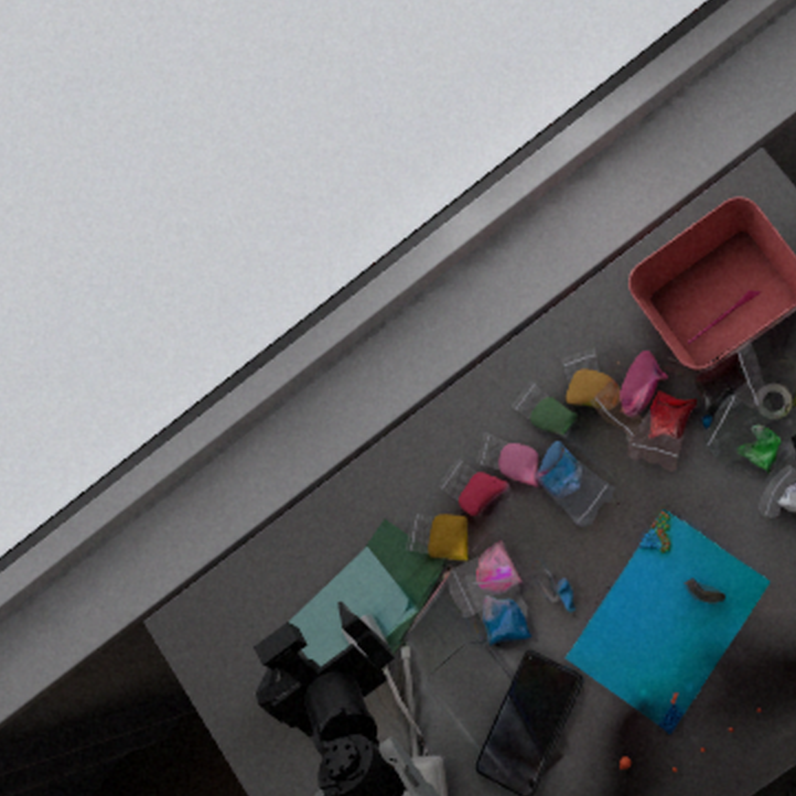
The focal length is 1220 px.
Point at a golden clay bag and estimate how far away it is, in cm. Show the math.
Position in the image: (448, 543)
Edge pixels: (408, 531), (467, 539)
Size in pixels = √((467 - 408)² + (539 - 531)²) = 60 px
Actual size ≈ 7.7 cm
Distance = focal length × actual size / size in pixels = 1220 × 7.7 / 60 = 156.6 cm
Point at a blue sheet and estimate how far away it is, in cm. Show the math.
Position in the image: (678, 644)
Edge pixels: (617, 696), (718, 544)
Size in pixels = √((718 - 617)² + (696 - 544)²) = 182 px
Actual size ≈ 21.4 cm
Distance = focal length × actual size / size in pixels = 1220 × 21.4 / 182 = 143.5 cm
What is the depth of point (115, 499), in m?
1.58
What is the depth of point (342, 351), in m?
1.57
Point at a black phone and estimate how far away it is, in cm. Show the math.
Position in the image: (530, 724)
Edge pixels: (500, 786), (557, 661)
Size in pixels = √((557 - 500)² + (786 - 661)²) = 137 px
Actual size ≈ 16.1 cm
Distance = focal length × actual size / size in pixels = 1220 × 16.1 / 137 = 143.4 cm
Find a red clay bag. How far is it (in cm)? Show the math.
Position in the image: (653, 439)
Edge pixels: (649, 462), (670, 397)
Size in pixels = √((670 - 649)² + (462 - 397)²) = 68 px
Actual size ≈ 8.2 cm
Distance = focal length × actual size / size in pixels = 1220 × 8.2 / 68 = 147.1 cm
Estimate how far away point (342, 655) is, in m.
1.24
